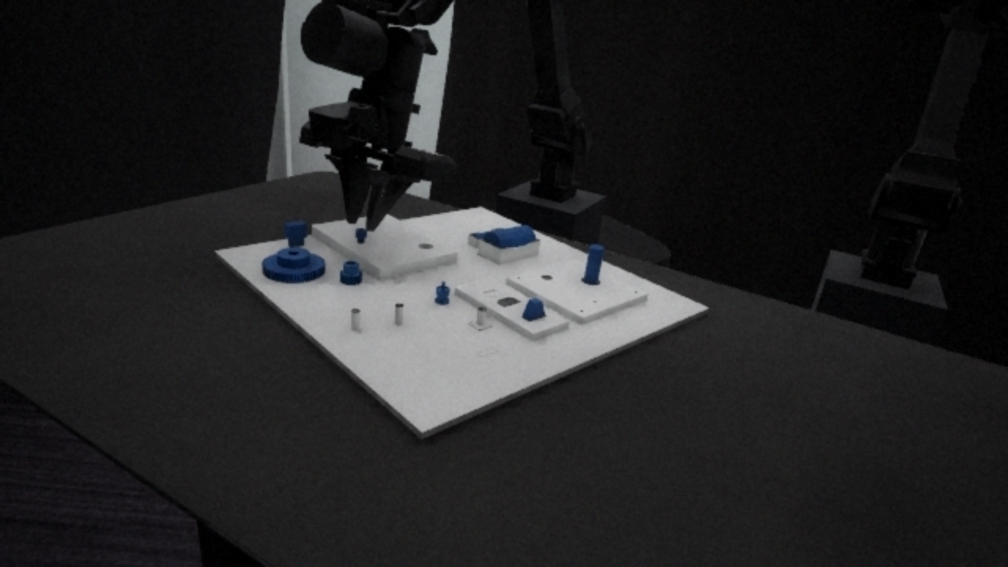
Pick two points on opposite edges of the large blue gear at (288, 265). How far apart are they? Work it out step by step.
Real size ≈ 6.3 cm
Edge pixels: (261, 265), (326, 265)
Apparent size = 326 - 261 = 65 px
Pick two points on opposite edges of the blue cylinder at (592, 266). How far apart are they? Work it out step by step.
Real size ≈ 4.4 cm
Edge pixels: (590, 283), (597, 244)
Apparent size = √((597 - 590)² + (283 - 244)²) = 40 px
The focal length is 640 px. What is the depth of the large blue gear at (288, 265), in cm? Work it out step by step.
Depth = focal length × real size / apparent size = 640 × 6.3 / 65 = 62.0 cm
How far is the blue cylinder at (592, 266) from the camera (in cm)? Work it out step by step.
Depth = focal length × real size / apparent size = 640 × 4.4 / 40 = 70.4 cm
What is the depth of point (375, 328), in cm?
57.5
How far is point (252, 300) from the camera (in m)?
0.617
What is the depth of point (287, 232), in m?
0.717
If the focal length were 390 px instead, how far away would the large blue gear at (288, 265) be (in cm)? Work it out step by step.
Depth = focal length × real size / apparent size = 390 × 6.3 / 65 = 37.8 cm
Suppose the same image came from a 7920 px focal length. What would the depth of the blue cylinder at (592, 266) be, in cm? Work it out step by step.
Depth = focal length × real size / apparent size = 7920 × 4.4 / 40 = 871.2 cm
